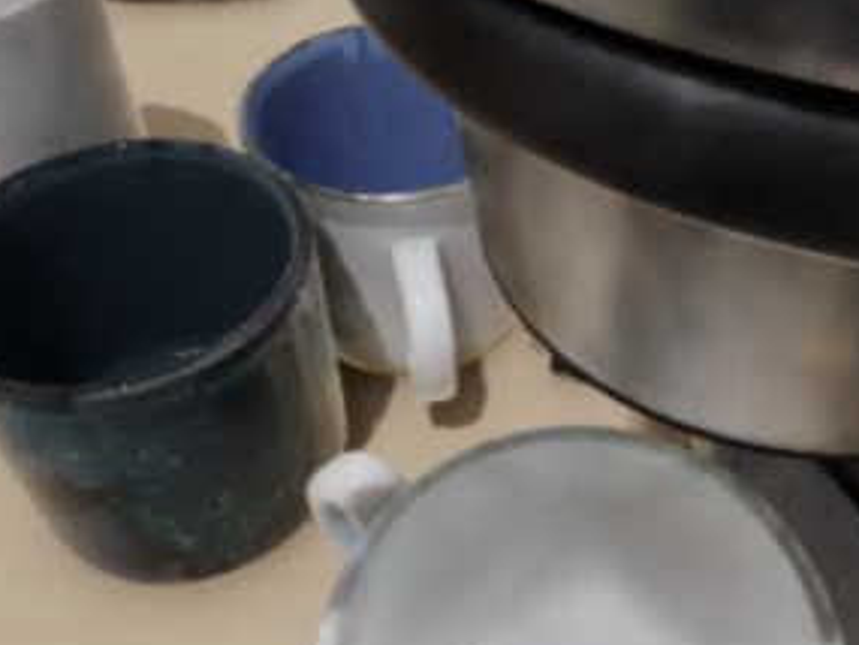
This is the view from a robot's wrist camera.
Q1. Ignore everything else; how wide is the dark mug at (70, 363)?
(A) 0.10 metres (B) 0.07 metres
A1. (A) 0.10 metres

